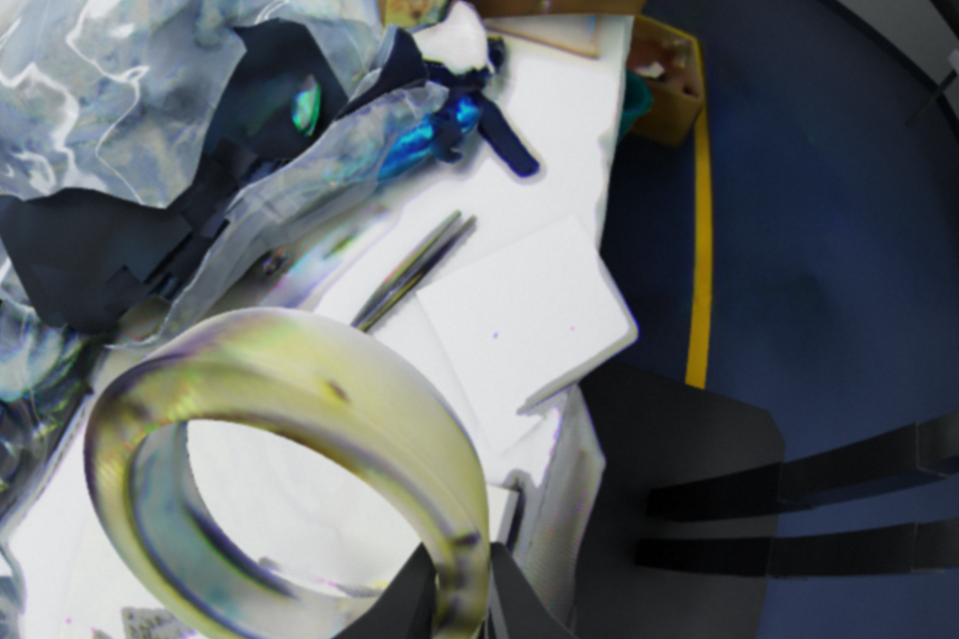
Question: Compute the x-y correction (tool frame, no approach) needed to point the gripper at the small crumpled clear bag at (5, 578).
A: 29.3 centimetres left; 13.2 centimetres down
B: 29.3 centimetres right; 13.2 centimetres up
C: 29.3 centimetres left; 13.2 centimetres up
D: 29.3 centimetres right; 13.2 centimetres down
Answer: A: 29.3 centimetres left; 13.2 centimetres down

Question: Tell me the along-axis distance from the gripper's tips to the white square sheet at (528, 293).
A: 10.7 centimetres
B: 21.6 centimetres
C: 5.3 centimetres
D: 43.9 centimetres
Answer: B: 21.6 centimetres

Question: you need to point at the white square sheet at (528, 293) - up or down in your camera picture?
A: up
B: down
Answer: A: up

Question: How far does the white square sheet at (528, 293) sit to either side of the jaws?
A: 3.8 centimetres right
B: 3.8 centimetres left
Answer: A: 3.8 centimetres right

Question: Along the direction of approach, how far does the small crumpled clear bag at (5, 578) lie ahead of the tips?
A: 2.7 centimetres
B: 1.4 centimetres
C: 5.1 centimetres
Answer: A: 2.7 centimetres

